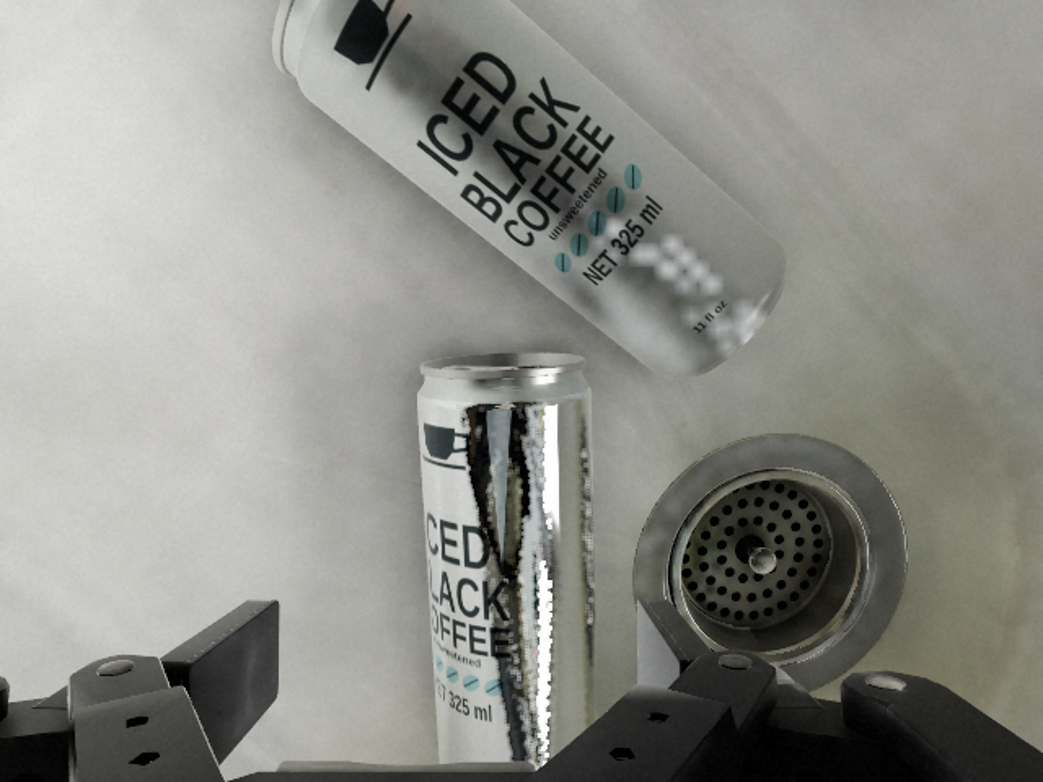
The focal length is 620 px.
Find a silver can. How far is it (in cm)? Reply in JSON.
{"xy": [525, 582], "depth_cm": 18.7}
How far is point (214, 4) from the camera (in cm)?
20.2
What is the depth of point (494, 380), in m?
0.181
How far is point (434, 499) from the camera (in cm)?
19.4
